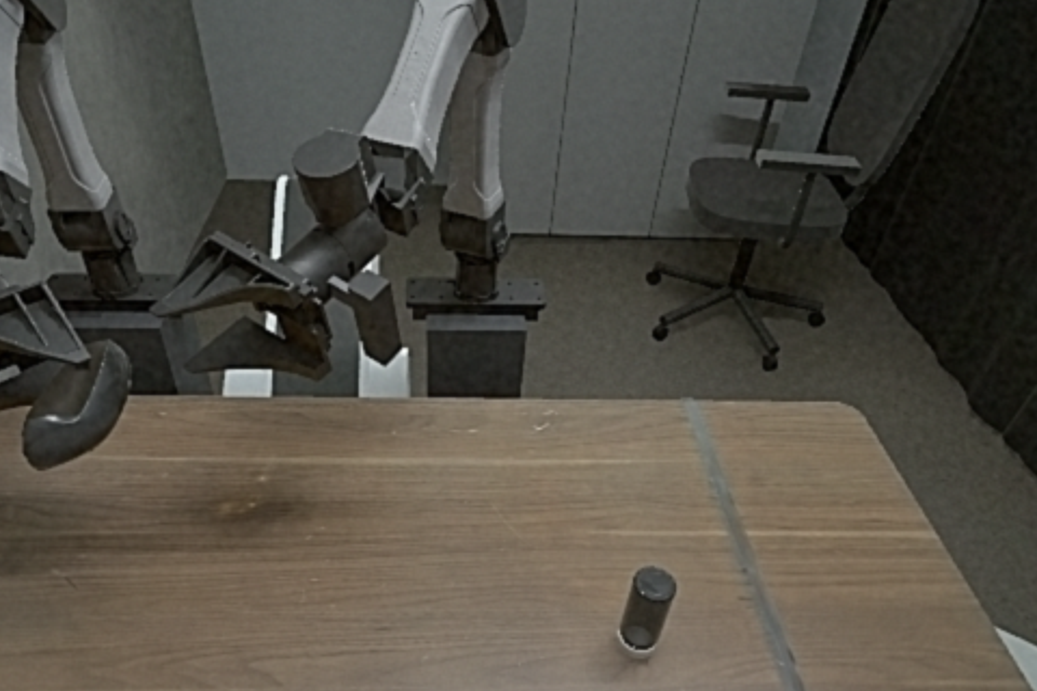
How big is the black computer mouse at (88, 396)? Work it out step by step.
Real size ≈ 11.7 cm
Edges: (32, 467), (124, 352)
Apparent size = √((124 − 32)² + (467 − 352)²) = 147 px
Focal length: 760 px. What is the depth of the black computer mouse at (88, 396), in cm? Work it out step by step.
Distance = focal length × real size / apparent size = 760 × 11.7 / 147 = 60.5 cm
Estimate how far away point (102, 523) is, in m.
0.767
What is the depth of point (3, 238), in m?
0.701
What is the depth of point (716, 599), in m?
0.731
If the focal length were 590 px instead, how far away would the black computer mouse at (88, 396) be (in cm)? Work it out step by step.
Distance = focal length × real size / apparent size = 590 × 11.7 / 147 = 47.0 cm
